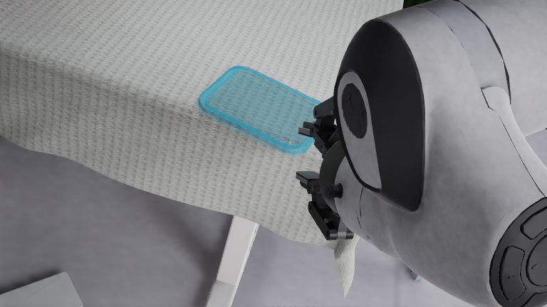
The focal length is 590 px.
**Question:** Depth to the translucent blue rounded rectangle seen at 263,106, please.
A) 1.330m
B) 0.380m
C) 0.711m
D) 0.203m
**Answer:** C

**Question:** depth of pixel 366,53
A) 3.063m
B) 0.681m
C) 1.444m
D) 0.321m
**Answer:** D

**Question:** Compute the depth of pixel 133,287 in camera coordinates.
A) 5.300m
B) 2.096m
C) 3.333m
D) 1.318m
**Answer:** D

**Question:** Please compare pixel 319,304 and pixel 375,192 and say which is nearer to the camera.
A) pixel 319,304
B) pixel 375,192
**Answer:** B

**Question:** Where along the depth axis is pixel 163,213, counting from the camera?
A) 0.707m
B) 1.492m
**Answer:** B

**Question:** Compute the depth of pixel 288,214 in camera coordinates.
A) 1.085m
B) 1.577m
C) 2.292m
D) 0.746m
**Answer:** D

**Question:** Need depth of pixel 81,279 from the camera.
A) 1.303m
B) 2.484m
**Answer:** A

